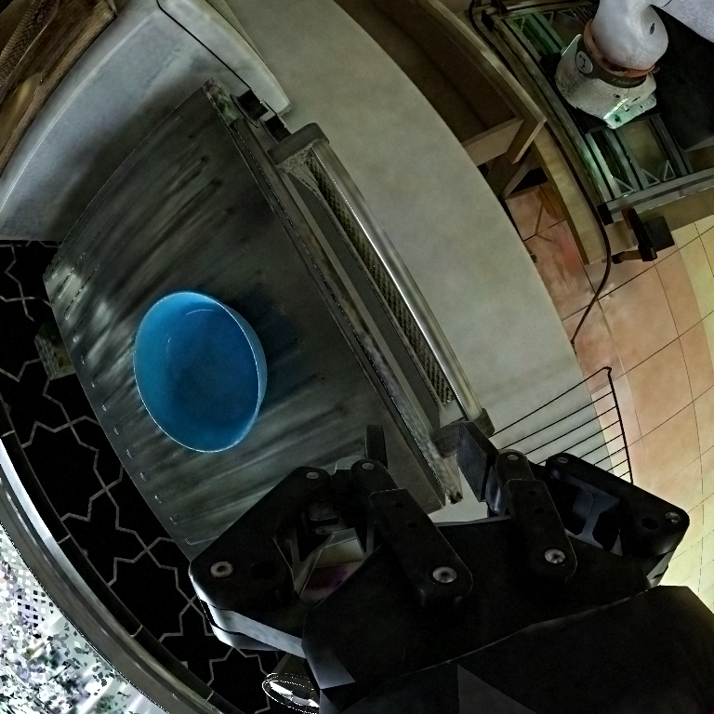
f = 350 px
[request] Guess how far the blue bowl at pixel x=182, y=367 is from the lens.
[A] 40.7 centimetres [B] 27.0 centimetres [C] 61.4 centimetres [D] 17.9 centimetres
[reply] B
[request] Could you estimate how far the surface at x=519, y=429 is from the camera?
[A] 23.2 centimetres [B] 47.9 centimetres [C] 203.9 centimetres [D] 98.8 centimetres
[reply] B
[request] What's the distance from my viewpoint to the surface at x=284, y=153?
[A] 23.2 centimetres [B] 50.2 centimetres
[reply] A
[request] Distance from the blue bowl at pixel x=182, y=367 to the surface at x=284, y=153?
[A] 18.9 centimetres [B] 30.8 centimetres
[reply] A
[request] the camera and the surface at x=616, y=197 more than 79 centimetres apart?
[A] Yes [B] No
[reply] B
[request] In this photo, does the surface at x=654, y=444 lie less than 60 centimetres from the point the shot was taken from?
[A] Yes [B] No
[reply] B
